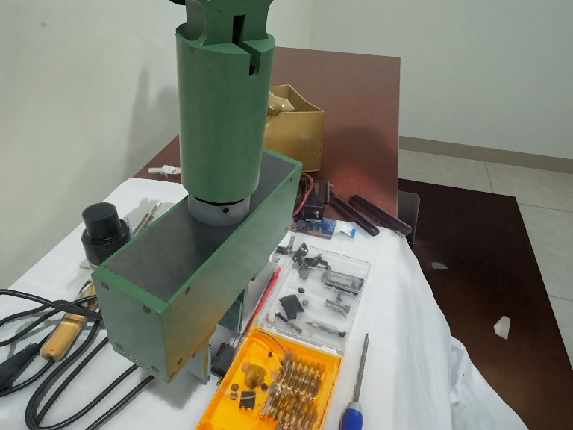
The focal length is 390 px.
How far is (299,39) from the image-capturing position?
6.057 feet

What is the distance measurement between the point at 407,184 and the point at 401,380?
1.729 m

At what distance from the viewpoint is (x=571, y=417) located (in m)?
1.054

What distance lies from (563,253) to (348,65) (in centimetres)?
123.0

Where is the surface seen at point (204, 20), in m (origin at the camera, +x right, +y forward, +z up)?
(-0.032, 0.153, 0.077)

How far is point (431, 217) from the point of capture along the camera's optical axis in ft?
5.752

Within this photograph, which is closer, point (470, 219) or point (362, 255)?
point (362, 255)

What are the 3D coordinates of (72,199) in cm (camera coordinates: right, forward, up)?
(-34.7, 63.2, 2.5)

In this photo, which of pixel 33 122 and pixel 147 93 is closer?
pixel 33 122

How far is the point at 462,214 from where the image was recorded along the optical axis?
177.6 centimetres

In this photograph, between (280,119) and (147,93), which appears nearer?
(280,119)

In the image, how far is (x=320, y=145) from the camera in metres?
0.591

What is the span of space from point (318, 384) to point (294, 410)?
0.100ft

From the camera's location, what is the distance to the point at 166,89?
2.736 ft

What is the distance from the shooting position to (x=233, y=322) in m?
0.345

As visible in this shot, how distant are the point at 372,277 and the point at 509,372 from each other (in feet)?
3.274

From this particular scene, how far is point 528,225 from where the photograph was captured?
68.08 inches
